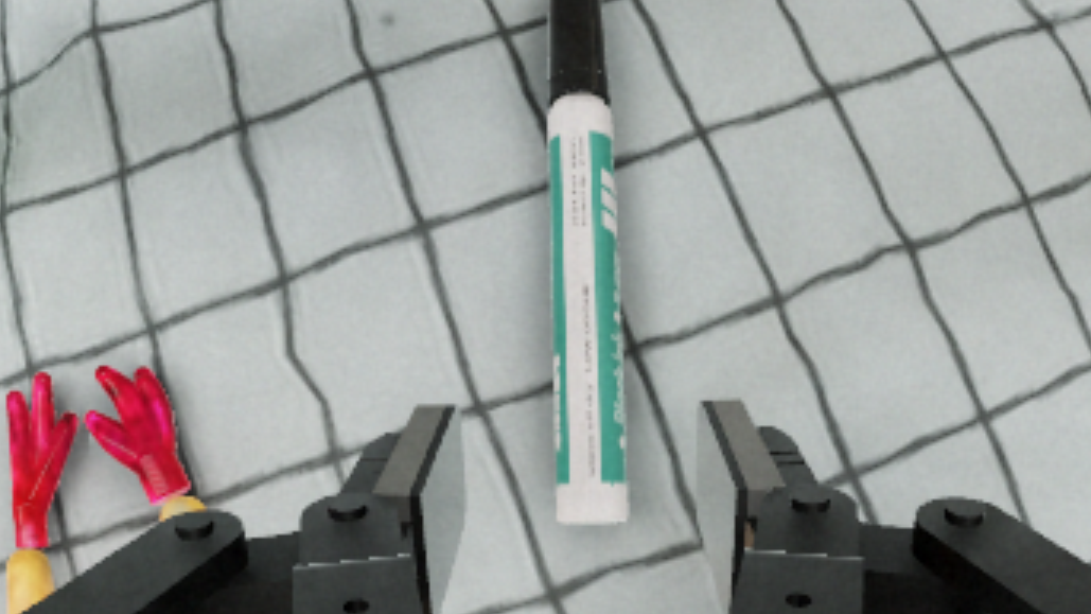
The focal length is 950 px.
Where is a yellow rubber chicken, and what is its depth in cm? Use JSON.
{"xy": [39, 453], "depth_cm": 21.5}
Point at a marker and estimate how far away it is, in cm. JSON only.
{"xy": [586, 268], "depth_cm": 21.8}
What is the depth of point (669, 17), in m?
0.255
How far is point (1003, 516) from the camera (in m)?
0.104
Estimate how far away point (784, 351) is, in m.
0.228
